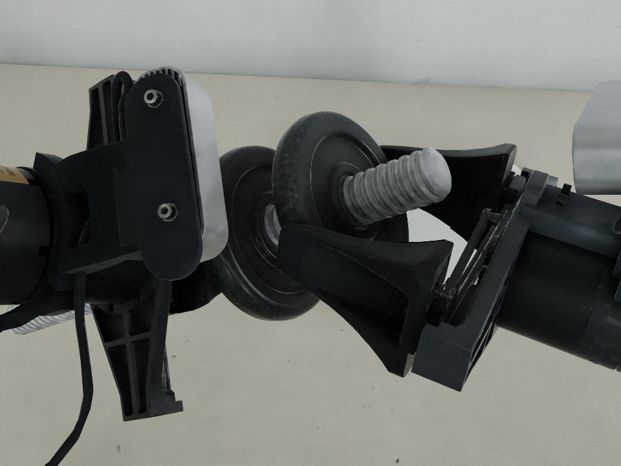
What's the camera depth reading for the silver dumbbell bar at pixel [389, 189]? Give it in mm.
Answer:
315mm
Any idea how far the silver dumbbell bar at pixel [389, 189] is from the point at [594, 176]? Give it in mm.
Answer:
100mm
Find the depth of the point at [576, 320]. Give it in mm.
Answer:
282mm
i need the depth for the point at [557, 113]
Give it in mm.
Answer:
864mm
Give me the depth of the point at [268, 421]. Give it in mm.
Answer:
631mm
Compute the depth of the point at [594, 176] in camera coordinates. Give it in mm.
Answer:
234mm
